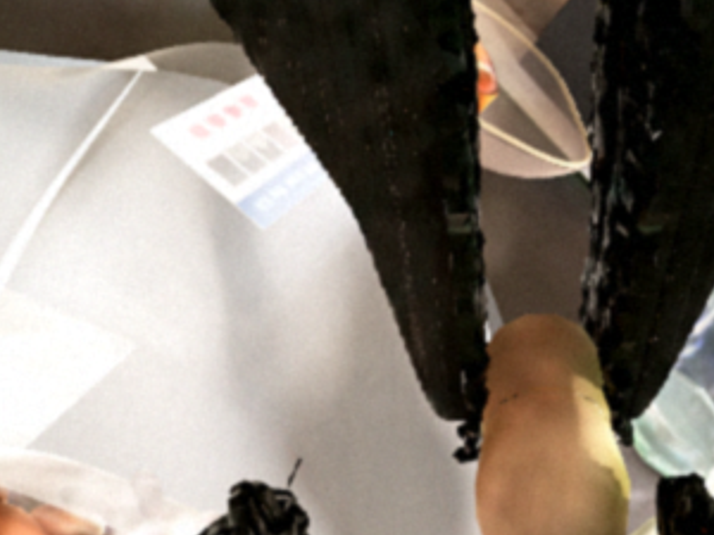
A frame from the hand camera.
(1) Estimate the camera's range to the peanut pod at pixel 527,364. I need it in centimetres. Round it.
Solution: I'd estimate 10 cm.
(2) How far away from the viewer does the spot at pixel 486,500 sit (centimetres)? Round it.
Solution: Maybe 9 cm.
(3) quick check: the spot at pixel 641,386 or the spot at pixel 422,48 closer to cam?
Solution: Closer: the spot at pixel 422,48
